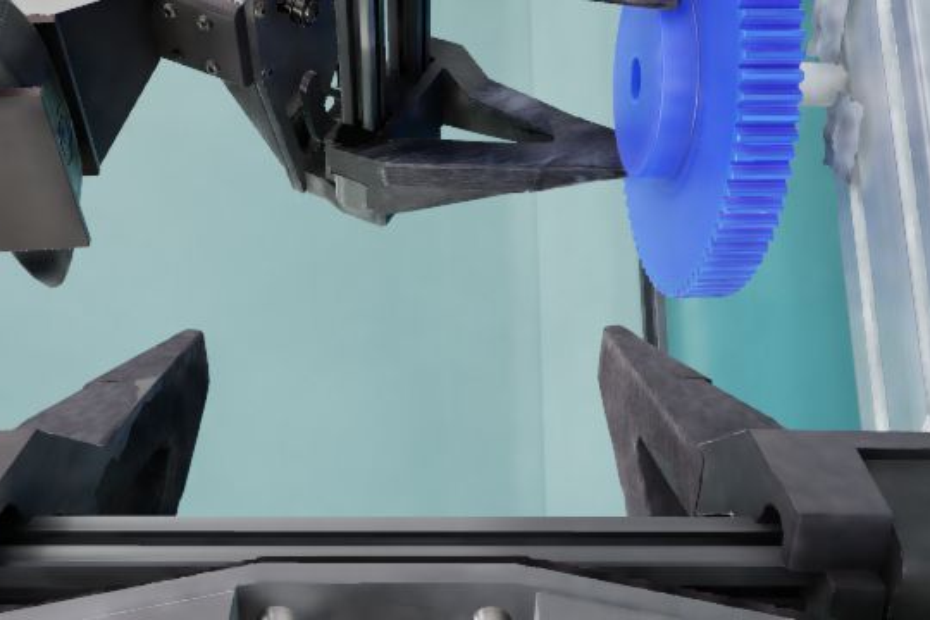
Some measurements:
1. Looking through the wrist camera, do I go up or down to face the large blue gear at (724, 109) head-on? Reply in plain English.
Should be up.
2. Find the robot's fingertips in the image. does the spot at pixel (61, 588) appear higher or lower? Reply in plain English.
In the image, the spot at pixel (61, 588) appears lower than the robot's fingertips.
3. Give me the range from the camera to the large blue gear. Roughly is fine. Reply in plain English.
Around 11 inches.
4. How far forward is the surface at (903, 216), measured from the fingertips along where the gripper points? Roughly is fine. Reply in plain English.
Still 3 inches.
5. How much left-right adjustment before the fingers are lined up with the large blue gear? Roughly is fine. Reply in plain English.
Approximately 3 inches right.
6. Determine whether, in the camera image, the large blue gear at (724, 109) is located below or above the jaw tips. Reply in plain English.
The large blue gear at (724, 109) appears above the jaw tips in the camera image.
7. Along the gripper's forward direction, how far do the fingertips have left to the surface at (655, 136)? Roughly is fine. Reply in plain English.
Estimated 4 inches.
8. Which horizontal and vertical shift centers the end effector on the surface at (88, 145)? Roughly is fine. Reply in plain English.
Move the gripper 4 inches left and 0 inches up.
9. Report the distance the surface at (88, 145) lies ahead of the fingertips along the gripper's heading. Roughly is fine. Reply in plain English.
5 inches from the fingertips.
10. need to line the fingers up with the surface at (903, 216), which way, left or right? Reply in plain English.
right
